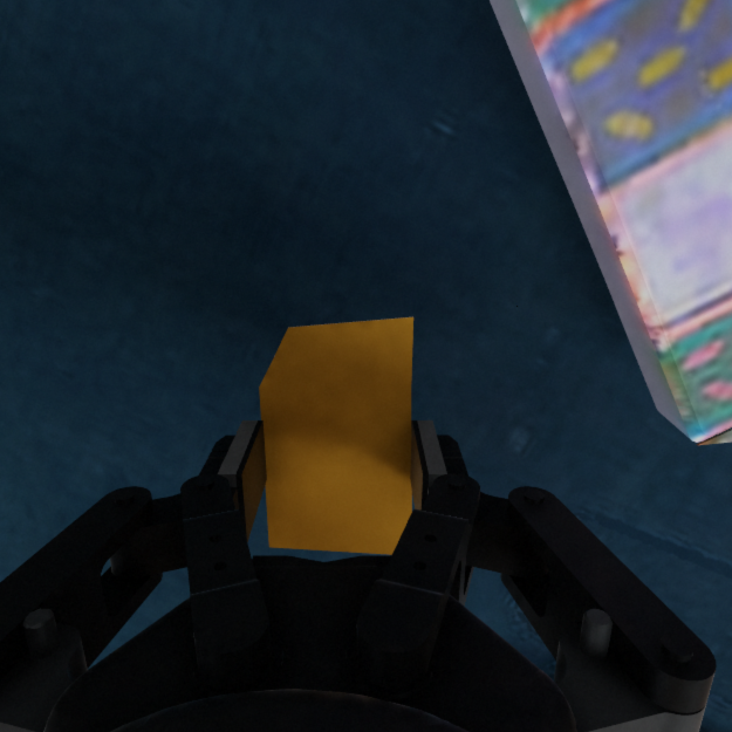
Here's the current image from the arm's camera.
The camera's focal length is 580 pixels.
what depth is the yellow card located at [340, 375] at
182 mm
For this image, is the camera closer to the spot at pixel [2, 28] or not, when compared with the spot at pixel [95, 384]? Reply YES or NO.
YES
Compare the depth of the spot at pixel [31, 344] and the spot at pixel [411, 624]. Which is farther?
The spot at pixel [31, 344]
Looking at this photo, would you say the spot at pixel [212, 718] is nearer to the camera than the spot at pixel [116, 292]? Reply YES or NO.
YES
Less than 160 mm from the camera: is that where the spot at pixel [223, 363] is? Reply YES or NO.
NO
